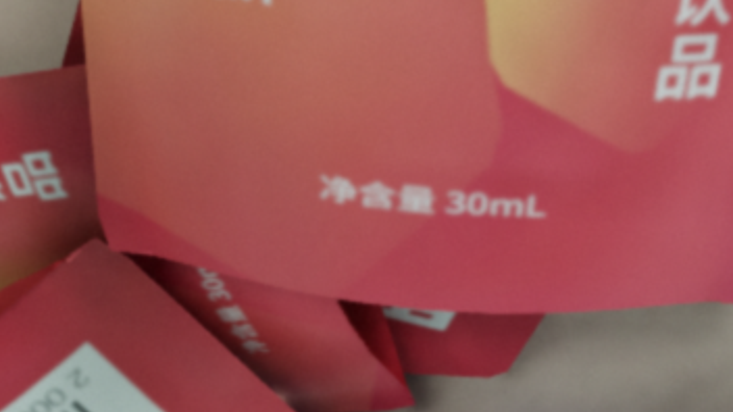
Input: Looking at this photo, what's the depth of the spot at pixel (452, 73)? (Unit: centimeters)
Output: Somewhere near 10.4 cm.
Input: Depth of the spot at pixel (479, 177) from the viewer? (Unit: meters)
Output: The camera is 0.109 m from the spot at pixel (479, 177).
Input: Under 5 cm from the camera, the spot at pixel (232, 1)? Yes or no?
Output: No.
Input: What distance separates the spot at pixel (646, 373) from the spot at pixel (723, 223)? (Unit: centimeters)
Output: It's about 6.4 cm.
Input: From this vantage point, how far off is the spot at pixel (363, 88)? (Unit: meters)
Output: Close to 0.106 m.
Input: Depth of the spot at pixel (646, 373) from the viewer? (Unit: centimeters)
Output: Its depth is about 17.5 cm.
